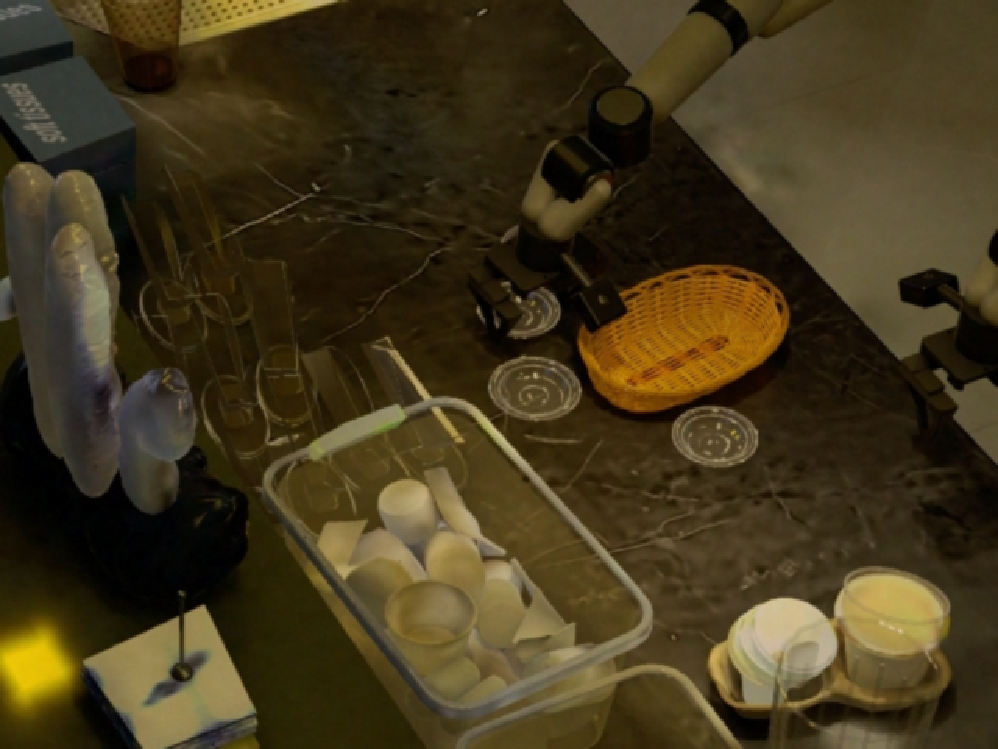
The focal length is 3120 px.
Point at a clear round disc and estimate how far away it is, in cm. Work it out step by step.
Location: (549, 390)
Endpoints: (488, 385), (579, 393)
Size in the image = sqrt((579 - 488)^2 + (393 - 385)^2) = 91 px
Actual size ≈ 9.2 cm
Depth = focal length * actual size / size in the image = 3120 * 9.2 / 91 = 315.4 cm
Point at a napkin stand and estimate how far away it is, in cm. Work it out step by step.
Location: (178, 681)
Endpoints: (121, 737), (230, 661)
Size in the image = sqrt((230 - 121)^2 + (737 - 661)^2) = 133 px
Actual size ≈ 11.0 cm
Depth = focal length * actual size / size in the image = 3120 * 11.0 / 133 = 258.0 cm
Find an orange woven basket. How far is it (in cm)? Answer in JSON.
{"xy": [629, 400], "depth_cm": 308.5}
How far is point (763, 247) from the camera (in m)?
3.310
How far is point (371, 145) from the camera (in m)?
3.399
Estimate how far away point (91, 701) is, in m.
2.564
